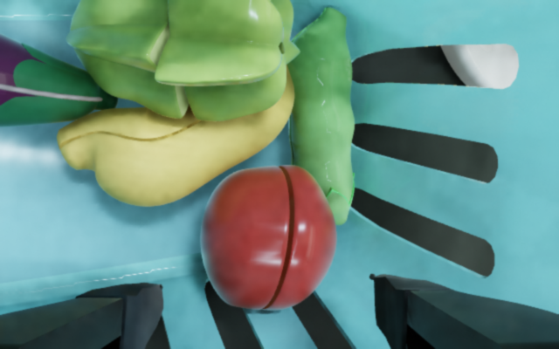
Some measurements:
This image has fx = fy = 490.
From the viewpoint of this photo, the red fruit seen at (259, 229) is 7 in away.
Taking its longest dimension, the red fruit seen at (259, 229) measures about 2 in.
